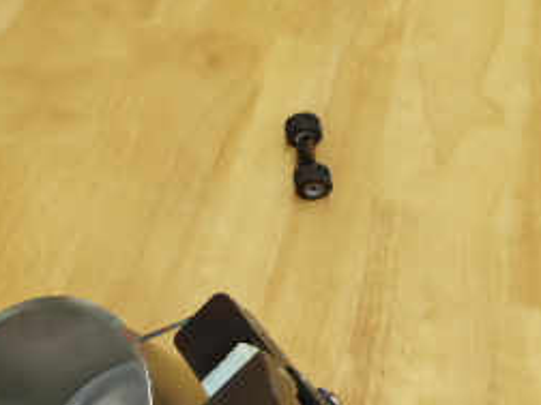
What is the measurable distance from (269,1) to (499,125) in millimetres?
169

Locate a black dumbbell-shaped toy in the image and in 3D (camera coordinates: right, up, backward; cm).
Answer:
(316, 185), at (2.5, 0.9, -56.3)

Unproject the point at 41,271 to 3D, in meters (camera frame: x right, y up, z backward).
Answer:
(-0.113, -0.034, -0.538)

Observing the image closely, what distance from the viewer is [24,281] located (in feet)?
1.75

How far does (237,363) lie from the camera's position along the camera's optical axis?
0.29 meters

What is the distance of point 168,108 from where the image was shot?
610mm

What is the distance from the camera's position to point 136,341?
0.33 m

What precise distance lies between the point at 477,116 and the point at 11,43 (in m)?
0.28

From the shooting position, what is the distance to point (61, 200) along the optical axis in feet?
1.85

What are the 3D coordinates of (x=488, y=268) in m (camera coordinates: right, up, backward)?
(0.117, -0.036, -0.555)

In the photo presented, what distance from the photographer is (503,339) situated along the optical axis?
0.53 meters

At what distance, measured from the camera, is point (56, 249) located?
0.55 metres

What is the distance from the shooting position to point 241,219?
1.853 feet
